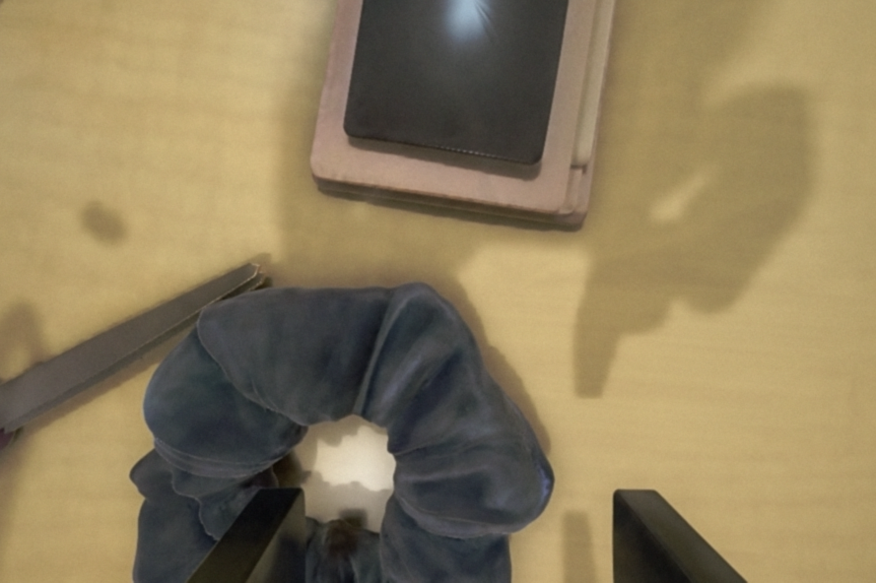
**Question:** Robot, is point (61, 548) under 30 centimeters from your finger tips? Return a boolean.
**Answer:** true

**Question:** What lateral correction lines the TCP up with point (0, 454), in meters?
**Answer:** 0.125 meters to the left, approximately.

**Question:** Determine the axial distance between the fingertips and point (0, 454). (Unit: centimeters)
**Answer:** Point (0, 454): 3.8 centimeters.

